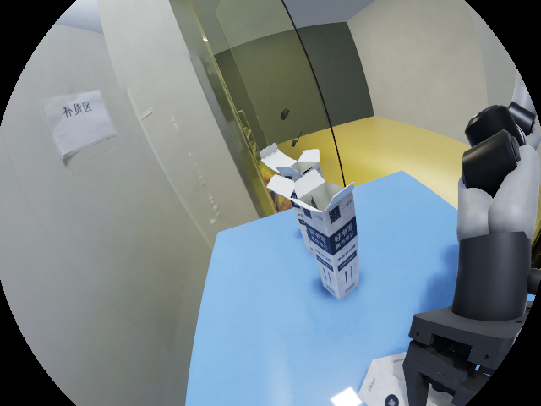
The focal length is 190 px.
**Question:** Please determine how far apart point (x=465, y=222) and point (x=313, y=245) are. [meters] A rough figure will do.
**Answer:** 0.19 meters

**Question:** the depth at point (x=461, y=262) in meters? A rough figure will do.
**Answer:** 0.07 meters

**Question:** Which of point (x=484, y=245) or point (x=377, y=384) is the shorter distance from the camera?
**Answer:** point (x=484, y=245)

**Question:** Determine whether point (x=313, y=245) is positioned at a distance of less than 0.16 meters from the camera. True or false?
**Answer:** false

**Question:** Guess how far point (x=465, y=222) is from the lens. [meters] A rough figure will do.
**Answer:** 0.08 meters

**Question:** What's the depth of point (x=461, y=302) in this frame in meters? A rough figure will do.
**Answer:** 0.06 meters

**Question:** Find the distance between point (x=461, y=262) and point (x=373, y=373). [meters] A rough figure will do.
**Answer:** 0.12 meters

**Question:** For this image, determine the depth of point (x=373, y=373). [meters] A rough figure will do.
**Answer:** 0.10 meters

